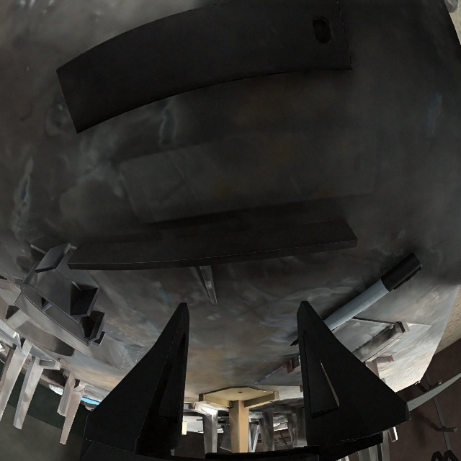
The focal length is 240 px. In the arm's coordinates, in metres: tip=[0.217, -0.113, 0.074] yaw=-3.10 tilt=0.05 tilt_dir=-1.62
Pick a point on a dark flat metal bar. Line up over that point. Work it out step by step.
Dark flat metal bar: at (197, 34)
Spot straight below the gripper: (240, 245)
Offset right in the image ≈ -0.023 m
Offset up in the image ≈ 0.130 m
Image right, in the arm's axes = (cos(yaw), sin(yaw)) = (cos(-3.10), sin(-3.10)) = (-0.999, -0.042)
Image up, in the arm's axes = (-sin(yaw), cos(yaw)) = (0.042, -0.999)
Move = offset right * image right + offset up * image up = -0.023 * (-0.999, -0.042) + 0.130 * (0.042, -0.999) = (0.028, -0.129) m
Target = tip + move = (0.217, -0.113) + (0.028, -0.129) = (0.245, -0.242) m
Length of the move = sqrt(0.028^2 + (-0.129)^2) = 0.132 m
Lined up to begin with (within 0.02 m)? 0.132 >= 0.02, so no
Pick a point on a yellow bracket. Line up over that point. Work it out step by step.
Yellow bracket: at (240, 402)
Spot straight below the gripper: (240, 245)
Offset right in the image ≈ 0.013 m
Offset up in the image ≈ -0.428 m
Image right, in the arm's axes = (cos(yaw), sin(yaw)) = (cos(-3.10), sin(-3.10)) = (-0.999, -0.042)
Image up, in the arm's axes = (-sin(yaw), cos(yaw)) = (0.042, -0.999)
Move = offset right * image right + offset up * image up = 0.013 * (-0.999, -0.042) + (-0.428) * (0.042, -0.999) = (-0.031, 0.427) m
Target = tip + move = (0.217, -0.113) + (-0.031, 0.427) = (0.186, 0.314) m
Length of the move = sqrt((-0.031)^2 + 0.427^2) = 0.428 m
Lined up to begin with (within 0.02 m)? 0.428 >= 0.02, so no
